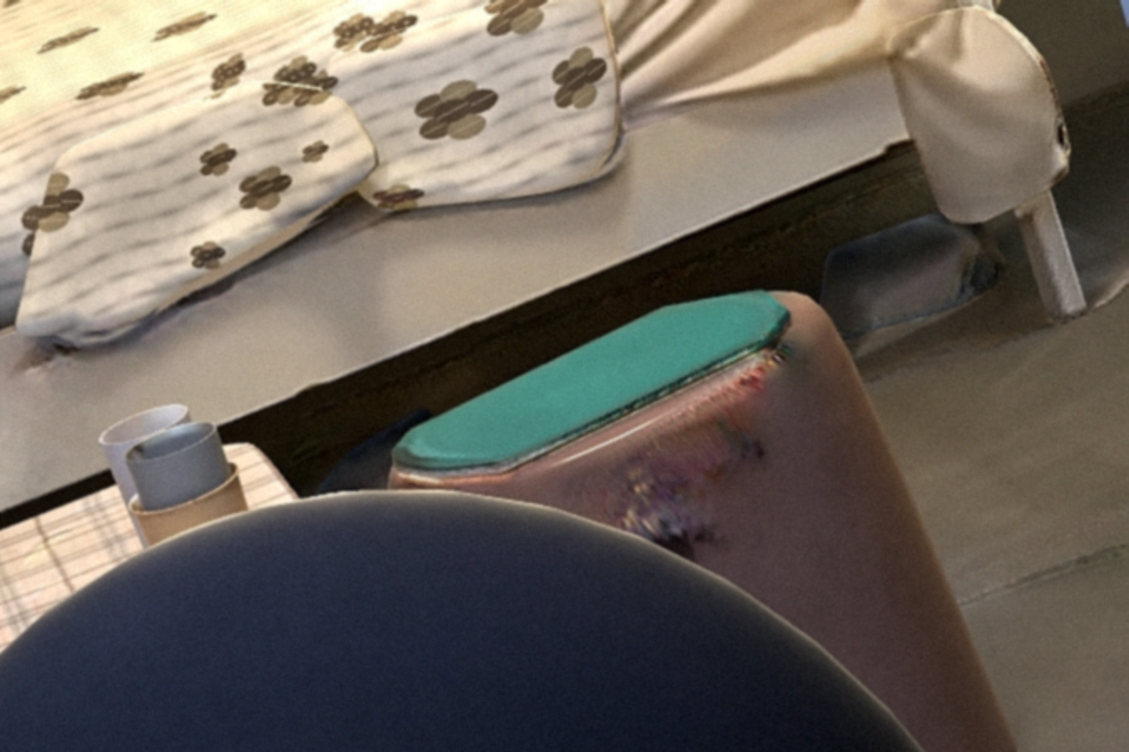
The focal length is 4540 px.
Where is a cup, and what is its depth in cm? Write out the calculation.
Position in the image: (172, 452)
Edges: (132, 481), (223, 450)
Apparent size = √((223 − 132)² + (481 − 450)²) = 96 px
True size ≈ 7.1 cm
Depth = focal length × true size / apparent size = 4540 × 7.1 / 96 = 335.8 cm
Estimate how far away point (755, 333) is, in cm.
370.6
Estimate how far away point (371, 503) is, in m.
2.598
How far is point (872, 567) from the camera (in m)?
3.737
